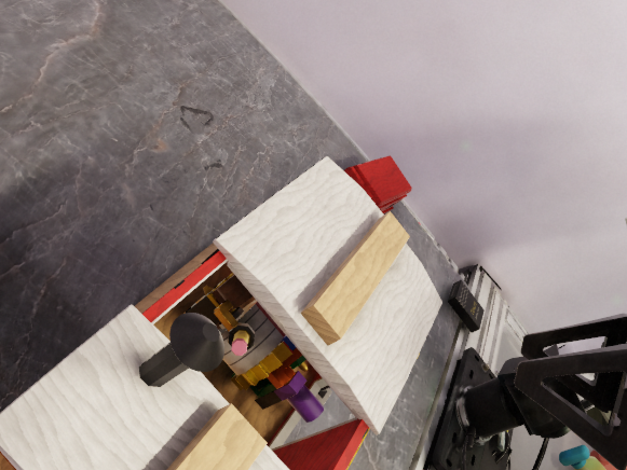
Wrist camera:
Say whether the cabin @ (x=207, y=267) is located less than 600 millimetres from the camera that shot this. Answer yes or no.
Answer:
yes
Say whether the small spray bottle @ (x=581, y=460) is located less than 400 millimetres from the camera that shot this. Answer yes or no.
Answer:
no
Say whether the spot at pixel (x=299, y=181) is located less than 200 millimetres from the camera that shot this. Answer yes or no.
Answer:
no
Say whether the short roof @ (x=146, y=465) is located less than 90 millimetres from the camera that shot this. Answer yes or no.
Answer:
no
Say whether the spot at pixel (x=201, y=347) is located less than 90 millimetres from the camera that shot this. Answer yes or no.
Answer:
no
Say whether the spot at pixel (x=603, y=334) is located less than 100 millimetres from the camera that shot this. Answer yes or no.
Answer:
no
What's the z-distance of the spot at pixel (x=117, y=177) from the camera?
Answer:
Close to 452 millimetres.
